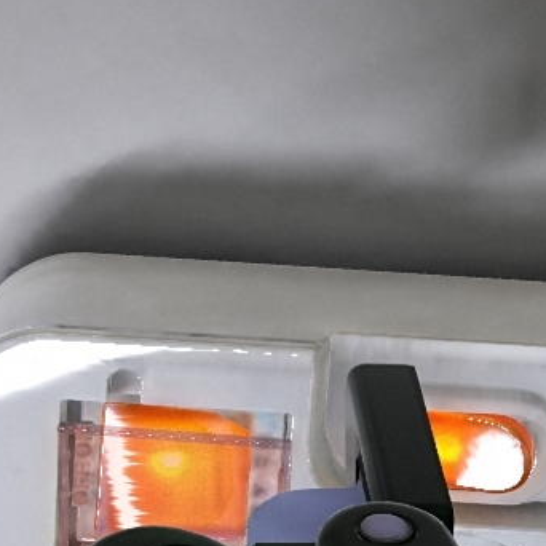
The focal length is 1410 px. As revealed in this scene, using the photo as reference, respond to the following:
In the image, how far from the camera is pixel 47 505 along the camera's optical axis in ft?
0.654

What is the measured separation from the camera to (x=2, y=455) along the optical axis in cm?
19.7

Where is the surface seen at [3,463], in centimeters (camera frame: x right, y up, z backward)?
(-3.7, -2.6, -19.7)

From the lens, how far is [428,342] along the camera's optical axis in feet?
0.652

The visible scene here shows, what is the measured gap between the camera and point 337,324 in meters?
0.201

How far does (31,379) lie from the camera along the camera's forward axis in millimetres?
193

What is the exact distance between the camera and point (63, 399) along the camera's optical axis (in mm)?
198

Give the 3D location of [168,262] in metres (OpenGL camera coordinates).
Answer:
(-0.017, 0.002, -0.222)

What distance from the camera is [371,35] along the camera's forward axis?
0.218 m

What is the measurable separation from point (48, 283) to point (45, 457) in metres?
0.027

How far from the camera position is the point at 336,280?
220 mm

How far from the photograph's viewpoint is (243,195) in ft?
0.742

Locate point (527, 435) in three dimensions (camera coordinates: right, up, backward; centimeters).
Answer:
(3.6, -2.3, -20.0)

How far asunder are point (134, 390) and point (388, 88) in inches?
2.50
